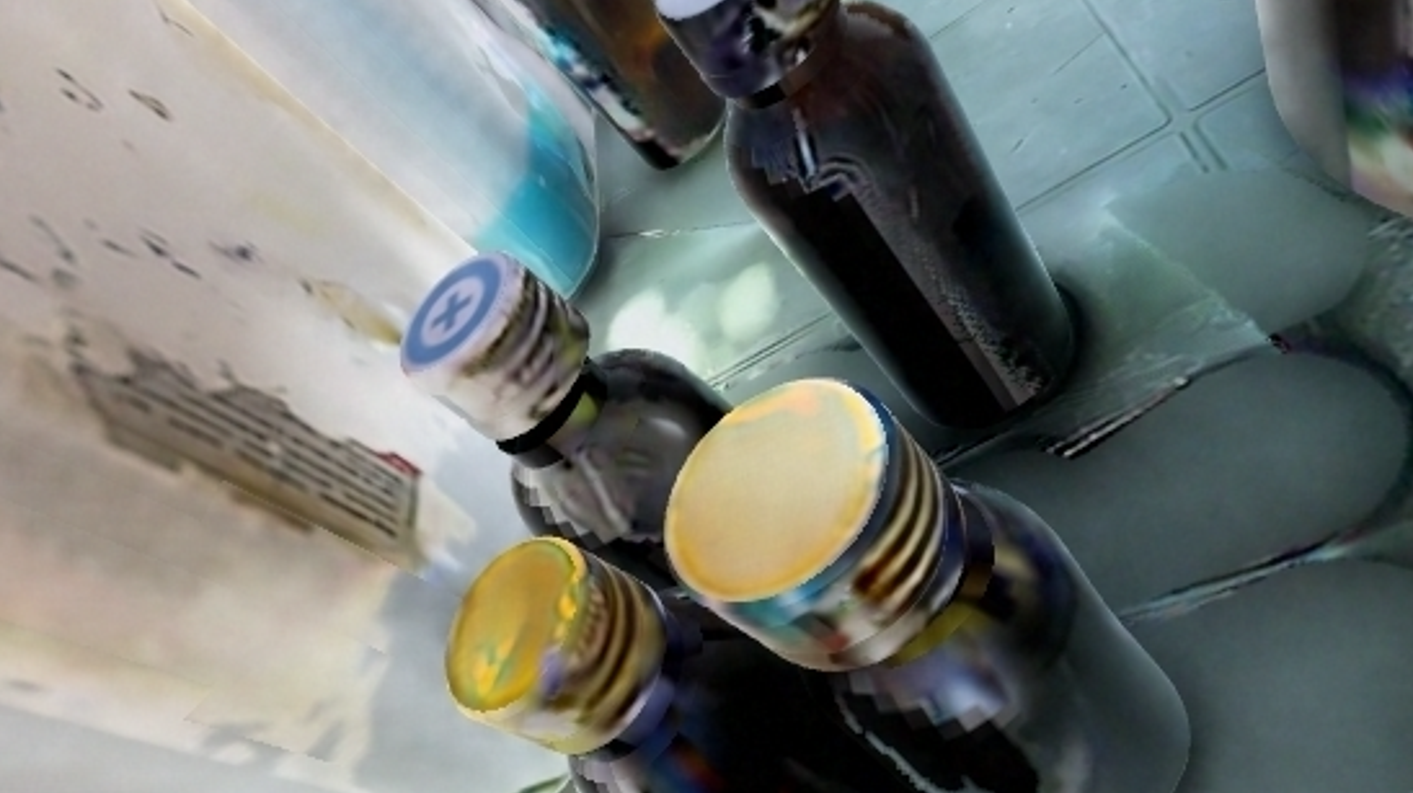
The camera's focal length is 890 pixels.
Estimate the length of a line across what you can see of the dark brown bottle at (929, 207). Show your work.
Actual size ≈ 4.4 cm
Opposite edges: (821, 296), (989, 159)
Size in the image = sqrt((989 - 821)^2 + (296 - 159)^2) = 217 px
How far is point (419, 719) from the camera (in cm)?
19.1
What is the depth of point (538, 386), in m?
0.142
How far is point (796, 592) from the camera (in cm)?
9.3
